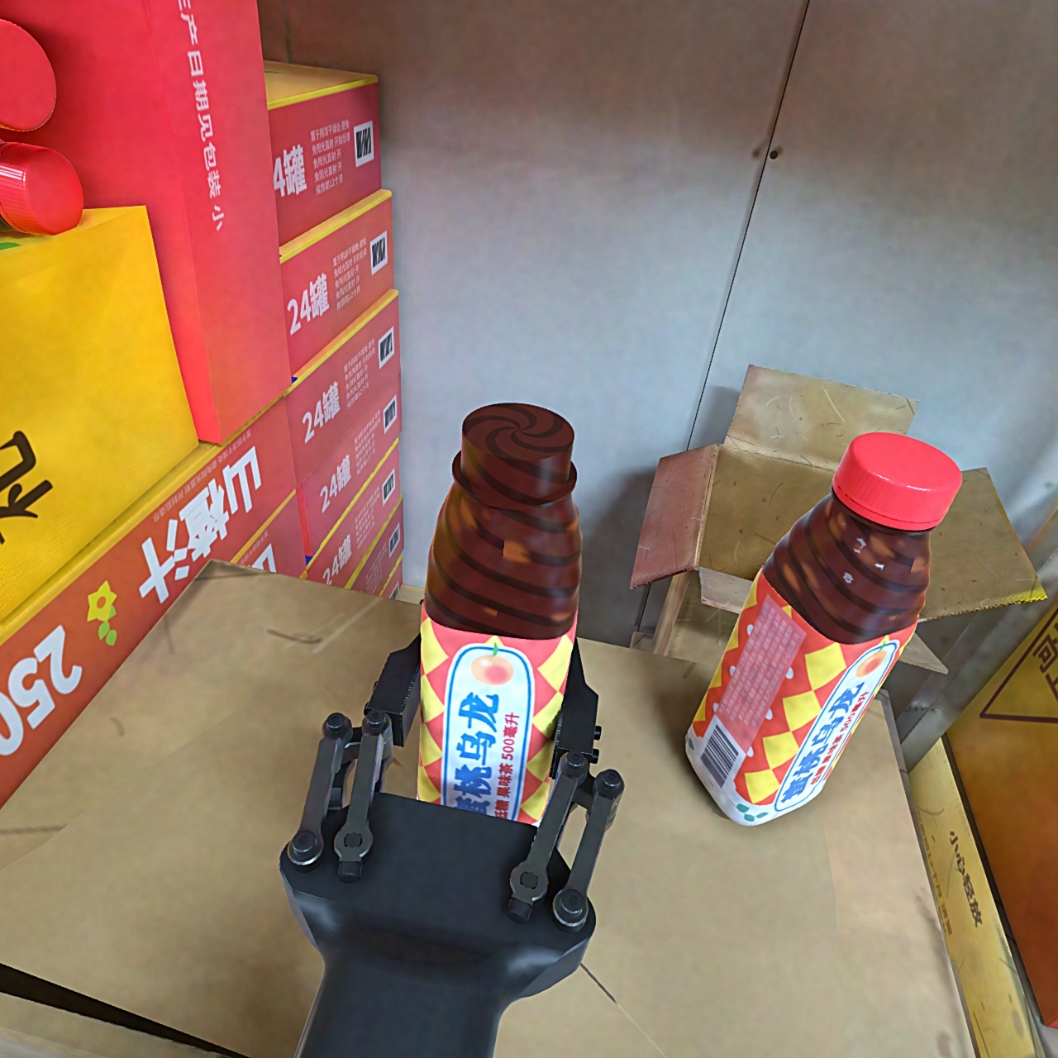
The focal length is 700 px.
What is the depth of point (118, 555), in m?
0.410
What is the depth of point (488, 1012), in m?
0.177
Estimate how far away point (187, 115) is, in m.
0.368
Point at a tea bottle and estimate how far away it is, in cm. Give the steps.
Location: (510, 620)
Edges: (423, 602), (576, 620)
Size in pixels = sqrt((576 - 423)**2 + (620 - 602)**2) = 154 px
True size ~ 5.1 cm
Distance from the camera = focal length * true size / size in pixels = 700 * 5.1 / 154 = 23.2 cm
